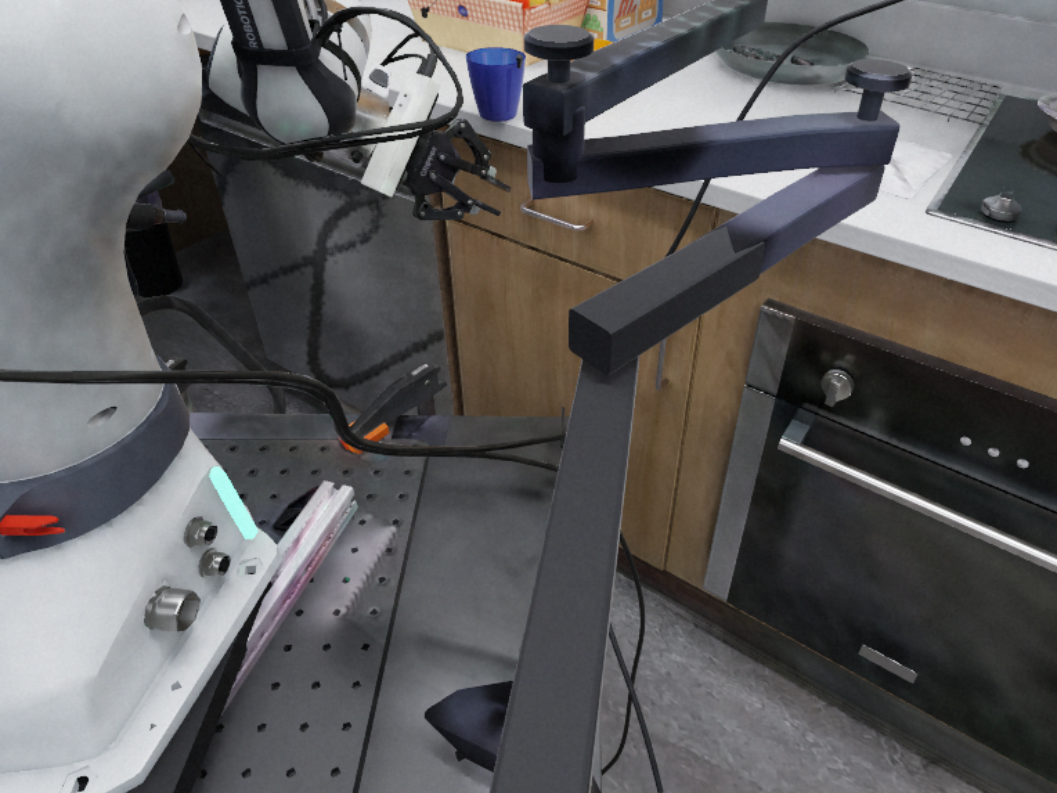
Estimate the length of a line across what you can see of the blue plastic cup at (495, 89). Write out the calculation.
Real size ≈ 10.3 cm
Opposite edges: (495, 47), (495, 121)
Size in pixels = 121 − 47 = 74 px
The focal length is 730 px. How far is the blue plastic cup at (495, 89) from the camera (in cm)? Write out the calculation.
Distance = focal length × real size / size in pixels = 730 × 10.3 / 74 = 101.6 cm
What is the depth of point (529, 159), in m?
0.35
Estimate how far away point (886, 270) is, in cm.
81.5
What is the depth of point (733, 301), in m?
0.95
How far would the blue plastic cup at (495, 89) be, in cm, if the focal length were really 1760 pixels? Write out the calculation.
Distance = focal length × real size / size in pixels = 1760 × 10.3 / 74 = 245.0 cm
